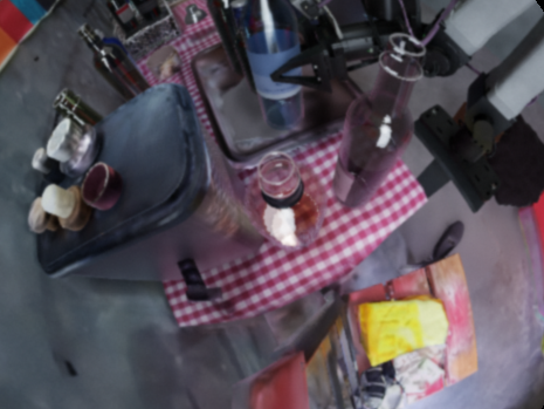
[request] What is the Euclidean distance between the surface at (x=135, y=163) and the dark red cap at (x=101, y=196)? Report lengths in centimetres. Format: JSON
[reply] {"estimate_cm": 3.5}
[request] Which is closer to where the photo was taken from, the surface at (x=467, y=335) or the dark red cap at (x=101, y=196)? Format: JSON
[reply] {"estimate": "dark red cap at (x=101, y=196)"}
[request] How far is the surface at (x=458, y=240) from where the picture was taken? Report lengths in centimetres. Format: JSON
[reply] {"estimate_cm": 84.8}
